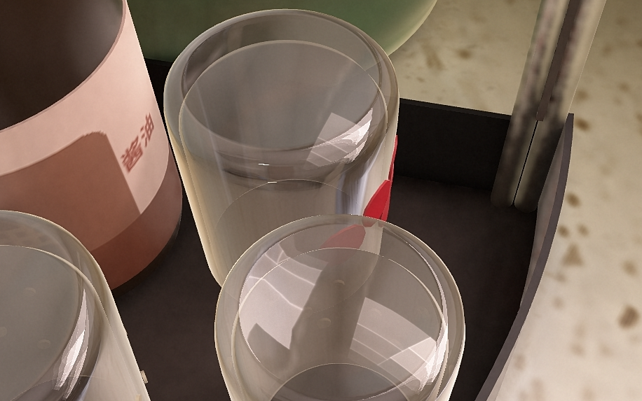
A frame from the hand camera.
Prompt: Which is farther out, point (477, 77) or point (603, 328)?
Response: point (477, 77)

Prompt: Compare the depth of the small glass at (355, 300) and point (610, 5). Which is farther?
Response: point (610, 5)

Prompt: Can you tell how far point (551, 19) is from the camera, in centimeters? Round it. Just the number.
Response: 18

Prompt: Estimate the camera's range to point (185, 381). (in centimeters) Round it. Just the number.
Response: 20

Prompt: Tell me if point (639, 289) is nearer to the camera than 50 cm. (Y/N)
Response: Y

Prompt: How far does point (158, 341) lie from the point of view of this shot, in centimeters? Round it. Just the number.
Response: 21

